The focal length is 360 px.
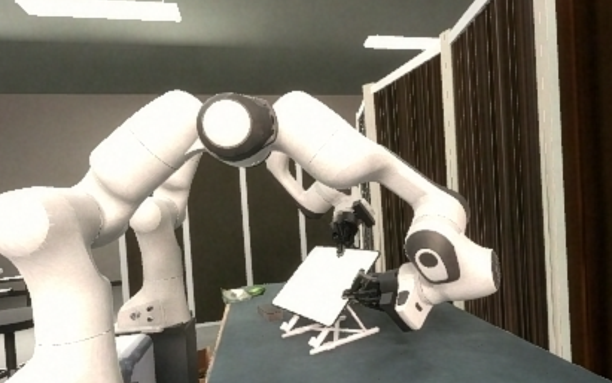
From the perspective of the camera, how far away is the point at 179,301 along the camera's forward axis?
1.094 metres

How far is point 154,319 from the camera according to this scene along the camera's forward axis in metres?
1.052

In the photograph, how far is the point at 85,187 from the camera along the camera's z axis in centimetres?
64.7

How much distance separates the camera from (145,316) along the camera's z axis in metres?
1.054

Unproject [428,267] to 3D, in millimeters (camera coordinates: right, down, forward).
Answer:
(213, 131, 593)

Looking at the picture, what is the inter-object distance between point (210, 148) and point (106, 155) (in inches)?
6.99

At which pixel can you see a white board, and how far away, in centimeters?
(319, 277), 94.9 centimeters

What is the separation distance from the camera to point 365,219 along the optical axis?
1065 mm

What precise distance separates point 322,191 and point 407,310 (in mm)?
567

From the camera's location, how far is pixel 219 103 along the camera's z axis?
0.528m

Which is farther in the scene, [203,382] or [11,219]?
[203,382]

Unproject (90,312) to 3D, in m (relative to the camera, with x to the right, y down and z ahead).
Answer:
(-0.348, 0.198, 0.594)

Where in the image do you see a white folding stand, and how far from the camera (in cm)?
[319,339], 81.5 cm

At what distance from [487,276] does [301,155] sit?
1.215ft

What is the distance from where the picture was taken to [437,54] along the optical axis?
136.5 cm

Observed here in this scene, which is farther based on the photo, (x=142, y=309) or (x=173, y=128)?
(x=142, y=309)

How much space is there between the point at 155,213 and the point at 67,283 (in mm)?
450

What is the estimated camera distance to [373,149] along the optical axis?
0.612 meters

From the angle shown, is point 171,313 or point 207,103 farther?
point 171,313
